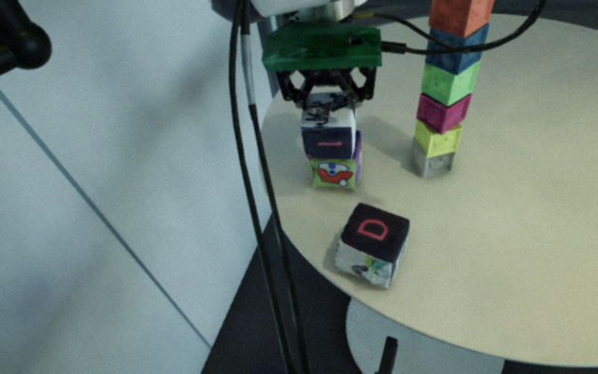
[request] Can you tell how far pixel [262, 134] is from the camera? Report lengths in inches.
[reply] 33.1
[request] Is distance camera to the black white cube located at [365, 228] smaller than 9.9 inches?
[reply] no
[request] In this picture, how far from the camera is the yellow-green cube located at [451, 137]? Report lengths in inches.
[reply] 25.4
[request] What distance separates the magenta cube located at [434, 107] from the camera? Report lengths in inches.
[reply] 24.0
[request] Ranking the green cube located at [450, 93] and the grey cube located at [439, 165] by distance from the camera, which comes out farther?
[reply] grey cube
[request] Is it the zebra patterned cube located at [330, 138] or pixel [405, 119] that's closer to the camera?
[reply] zebra patterned cube located at [330, 138]
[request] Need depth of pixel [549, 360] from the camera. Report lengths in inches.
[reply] 19.3
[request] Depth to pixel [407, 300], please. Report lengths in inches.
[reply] 22.1
